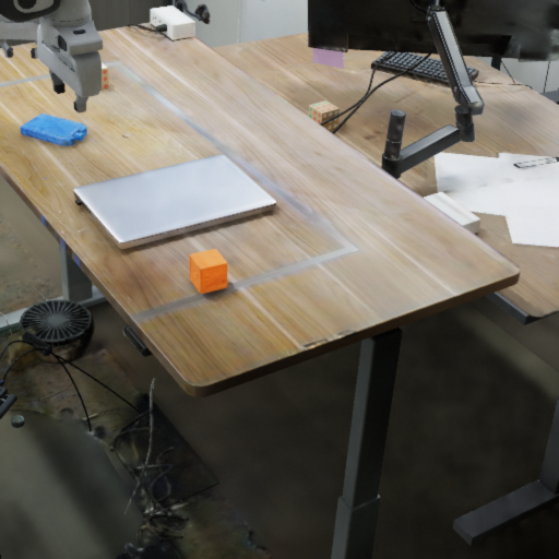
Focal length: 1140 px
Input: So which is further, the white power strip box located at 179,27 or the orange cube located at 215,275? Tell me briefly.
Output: The white power strip box.
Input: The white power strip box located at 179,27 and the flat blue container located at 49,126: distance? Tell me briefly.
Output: roughly 0.64 m
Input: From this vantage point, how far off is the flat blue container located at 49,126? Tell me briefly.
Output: 2.60 m or so.
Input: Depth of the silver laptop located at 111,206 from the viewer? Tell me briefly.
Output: 2.31 m or so.
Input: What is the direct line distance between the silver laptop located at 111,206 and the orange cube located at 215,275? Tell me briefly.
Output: Looks like 0.33 m.
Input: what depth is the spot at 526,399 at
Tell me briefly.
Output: Close to 3.27 m.
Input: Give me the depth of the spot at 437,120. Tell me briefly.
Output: 3.03 m.
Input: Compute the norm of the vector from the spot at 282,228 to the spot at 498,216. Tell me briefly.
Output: approx 0.59 m
